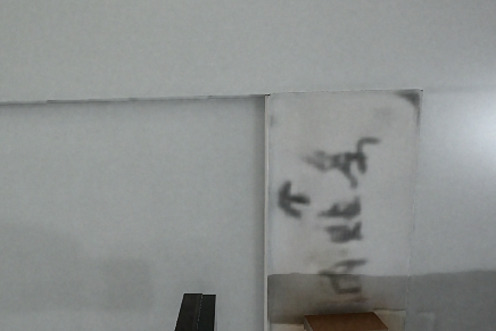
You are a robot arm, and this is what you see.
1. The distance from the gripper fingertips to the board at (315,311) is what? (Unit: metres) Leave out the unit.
0.052
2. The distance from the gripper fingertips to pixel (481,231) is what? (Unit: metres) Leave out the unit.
0.119
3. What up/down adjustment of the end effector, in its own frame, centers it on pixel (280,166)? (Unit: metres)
0.051 up
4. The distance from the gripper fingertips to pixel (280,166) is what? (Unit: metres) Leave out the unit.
0.063
